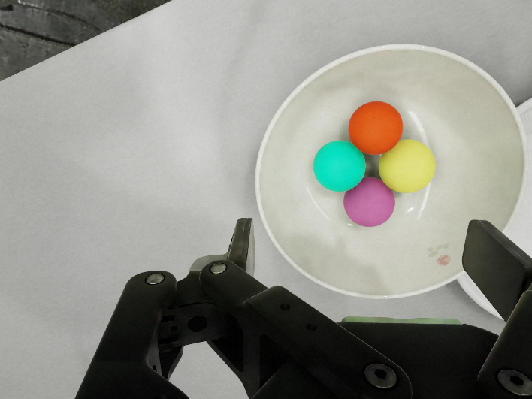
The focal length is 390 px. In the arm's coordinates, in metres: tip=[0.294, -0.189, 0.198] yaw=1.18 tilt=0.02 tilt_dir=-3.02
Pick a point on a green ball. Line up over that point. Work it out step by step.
Green ball: at (348, 161)
Going straight down, the gripper lands at: (328, 154)
Gap right in the image ~ 0.013 m
Gap up in the image ~ -0.003 m
Image right, in the arm's axes = (cos(yaw), sin(yaw)) = (cos(1.18), sin(1.18)) = (0.381, 0.925)
Image up, in the arm's axes = (-sin(yaw), cos(yaw)) = (-0.925, 0.381)
Move = gap right * image right + gap up * image up = 0.013 * (0.381, 0.925) + (-0.003) * (-0.925, 0.381) = (0.008, 0.011) m
Target = tip + move = (0.294, -0.189) + (0.008, 0.011) = (0.302, -0.178) m
Length of the move = sqrt(0.008**2 + 0.011**2) = 0.014 m
Already lined up (within 0.02 m)? 0.014 < 0.02, so yes
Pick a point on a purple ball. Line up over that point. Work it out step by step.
Purple ball: at (372, 206)
Going straight down, the gripper lands at: (328, 154)
Gap right in the image ~ 0.033 m
Gap up in the image ~ -0.037 m
Image right, in the arm's axes = (cos(yaw), sin(yaw)) = (cos(1.18), sin(1.18)) = (0.381, 0.925)
Image up, in the arm's axes = (-sin(yaw), cos(yaw)) = (-0.925, 0.381)
Move = gap right * image right + gap up * image up = 0.033 * (0.381, 0.925) + (-0.037) * (-0.925, 0.381) = (0.047, 0.016) m
Target = tip + move = (0.294, -0.189) + (0.047, 0.016) = (0.341, -0.173) m
Length of the move = sqrt(0.047**2 + 0.016**2) = 0.050 m
Already lined up (within 0.02 m)? 0.050 >= 0.02, so no
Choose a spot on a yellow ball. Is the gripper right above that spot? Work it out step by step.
Yellow ball: at (394, 168)
Going straight down, the gripper lands at: (328, 154)
Gap right in the image ~ 0.047 m
Gap up in the image ~ -0.009 m
Image right, in the arm's axes = (cos(yaw), sin(yaw)) = (cos(1.18), sin(1.18)) = (0.381, 0.925)
Image up, in the arm's axes = (-sin(yaw), cos(yaw)) = (-0.925, 0.381)
Move = gap right * image right + gap up * image up = 0.047 * (0.381, 0.925) + (-0.009) * (-0.925, 0.381) = (0.026, 0.040) m
Target = tip + move = (0.294, -0.189) + (0.026, 0.040) = (0.320, -0.149) m
Length of the move = sqrt(0.026**2 + 0.040**2) = 0.048 m
Lined up (within 0.02 m)? 0.048 >= 0.02, so no
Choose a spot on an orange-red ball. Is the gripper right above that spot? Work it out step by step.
Orange-red ball: at (374, 125)
Going straight down, the gripper lands at: (328, 154)
Gap right in the image ~ 0.029 m
Gap up in the image ~ 0.023 m
Image right, in the arm's axes = (cos(yaw), sin(yaw)) = (cos(1.18), sin(1.18)) = (0.381, 0.925)
Image up, in the arm's axes = (-sin(yaw), cos(yaw)) = (-0.925, 0.381)
Move = gap right * image right + gap up * image up = 0.029 * (0.381, 0.925) + 0.023 * (-0.925, 0.381) = (-0.010, 0.036) m
Target = tip + move = (0.294, -0.189) + (-0.010, 0.036) = (0.284, -0.153) m
Length of the move = sqrt((-0.010)**2 + 0.036**2) = 0.037 m
Lined up (within 0.02 m)? 0.037 >= 0.02, so no
